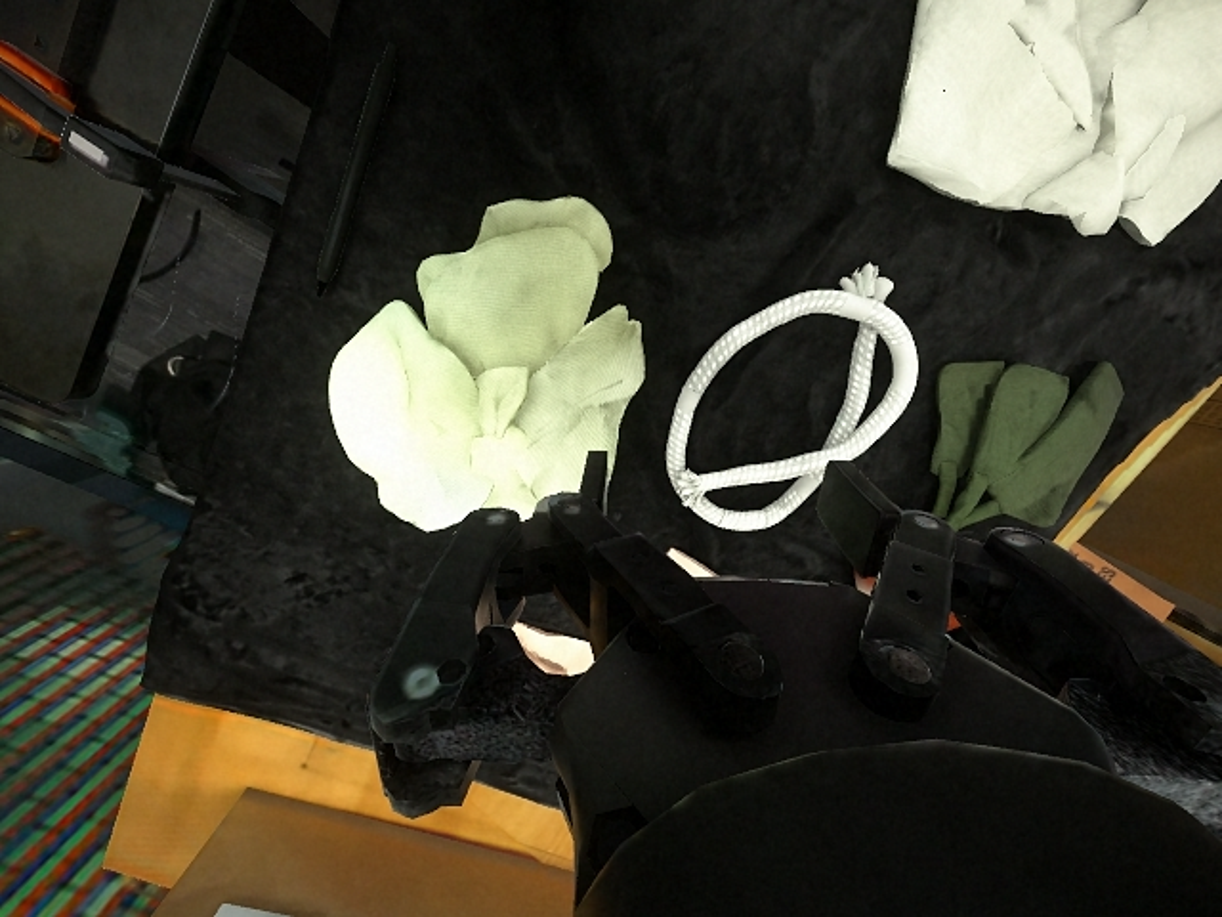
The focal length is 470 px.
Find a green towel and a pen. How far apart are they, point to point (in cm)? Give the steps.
Green towel: pixel (520, 436), depth ≈ 27.9 cm
Pen: pixel (340, 216), depth ≈ 27.4 cm
Difference across the image ≈ 16.6 cm
Depth difference = 27.9 − 27.4 = 0.5 cm
Distance = √(difference across the image² + depth difference²) = √(16.6² + 0.5²) = 16.6 cm
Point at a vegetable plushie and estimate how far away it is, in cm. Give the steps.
Pixel: (1001, 432)
Edges: (934, 447), (1099, 447)
Apparent span = 1099 − 934 = 165 px
Physical span ≈ 10.6 cm
Depth = focal length × physical span / apparent span = 470 × 10.6 / 165 = 30.2 cm
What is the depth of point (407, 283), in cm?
29.5
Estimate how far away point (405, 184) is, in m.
0.277
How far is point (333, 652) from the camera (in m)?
0.377
